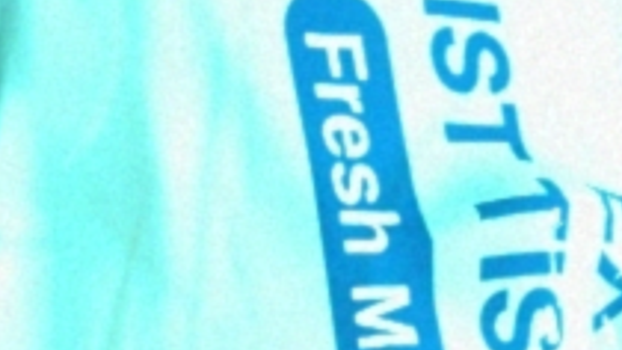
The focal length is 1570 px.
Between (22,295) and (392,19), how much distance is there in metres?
0.02

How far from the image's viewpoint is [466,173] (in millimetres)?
76

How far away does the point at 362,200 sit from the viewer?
0.249 ft

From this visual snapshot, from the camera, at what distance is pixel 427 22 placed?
3.17 inches

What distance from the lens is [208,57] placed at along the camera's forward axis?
0.265ft

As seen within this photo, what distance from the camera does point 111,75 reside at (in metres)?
0.08

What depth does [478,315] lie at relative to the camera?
7.4 centimetres

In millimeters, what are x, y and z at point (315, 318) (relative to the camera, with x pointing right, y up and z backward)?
(0, -7, -74)

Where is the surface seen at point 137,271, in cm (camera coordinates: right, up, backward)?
(-0.8, -0.5, -7.7)

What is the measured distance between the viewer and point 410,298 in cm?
7.4

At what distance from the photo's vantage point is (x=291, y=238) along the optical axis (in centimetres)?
7.6

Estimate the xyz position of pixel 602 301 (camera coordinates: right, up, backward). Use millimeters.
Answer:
(14, -6, -76)

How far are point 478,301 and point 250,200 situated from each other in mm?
12

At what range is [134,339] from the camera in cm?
7.6
